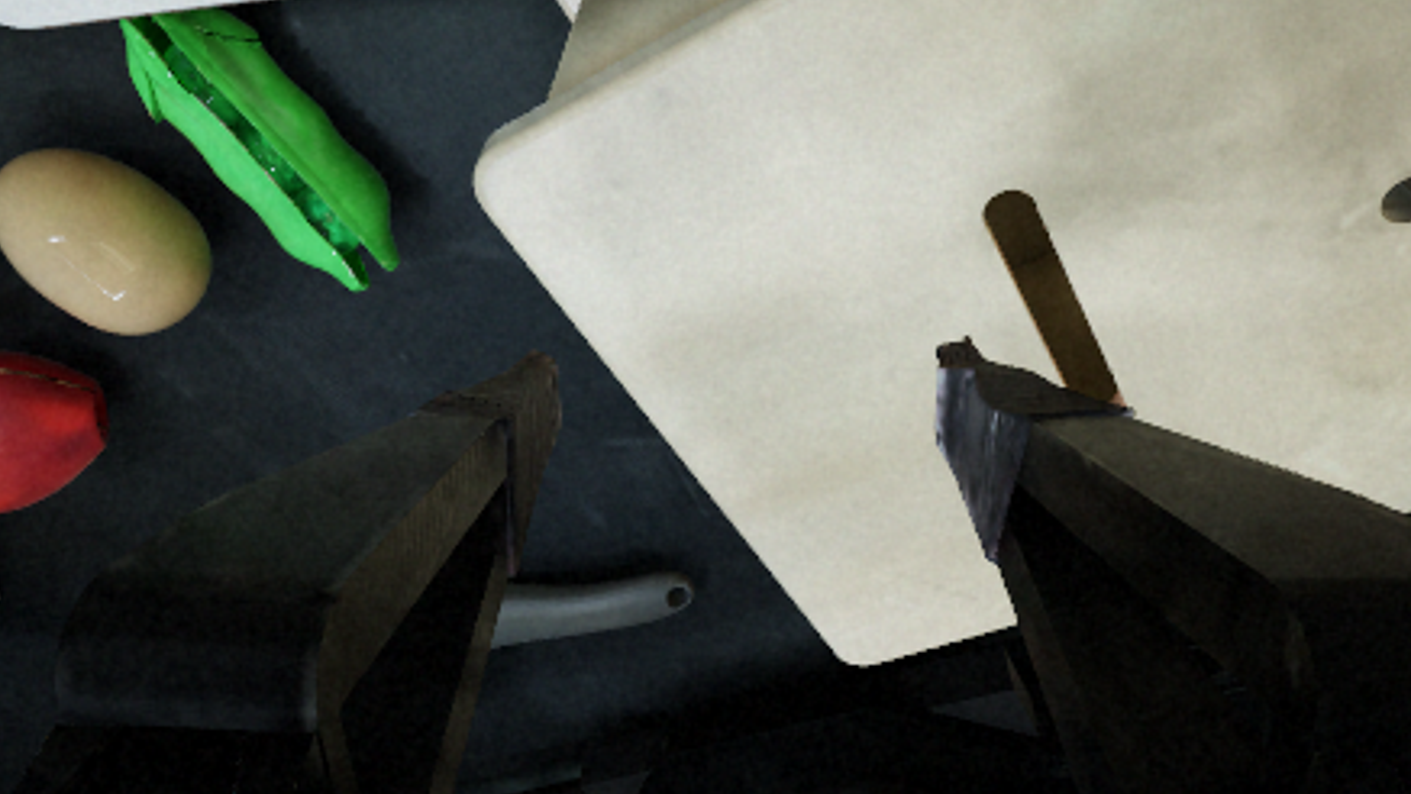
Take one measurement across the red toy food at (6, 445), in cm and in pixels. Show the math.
Actual size ≈ 4.5 cm
Opposite edges: (6, 371), (6, 512)
Size in pixels = 512 - 371 = 141 px
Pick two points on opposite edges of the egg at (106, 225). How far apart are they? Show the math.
Actual size ≈ 4.2 cm
Opposite edges: (51, 300), (145, 174)
Size in pixels = sqrt((145 - 51)^2 + (300 - 174)^2) = 157 px
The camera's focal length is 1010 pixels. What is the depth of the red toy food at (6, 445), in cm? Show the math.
Distance = focal length * actual size / size in pixels = 1010 * 4.5 / 141 = 32.2 cm
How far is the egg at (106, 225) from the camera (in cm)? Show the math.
Distance = focal length * actual size / size in pixels = 1010 * 4.2 / 157 = 27.0 cm
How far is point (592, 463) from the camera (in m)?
0.355
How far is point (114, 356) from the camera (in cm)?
34.1
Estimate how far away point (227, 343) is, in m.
0.334
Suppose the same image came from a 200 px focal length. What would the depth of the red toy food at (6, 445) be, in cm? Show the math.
Distance = focal length * actual size / size in pixels = 200 * 4.5 / 141 = 6.4 cm
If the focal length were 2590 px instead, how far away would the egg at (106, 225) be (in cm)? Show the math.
Distance = focal length * actual size / size in pixels = 2590 * 4.2 / 157 = 69.3 cm
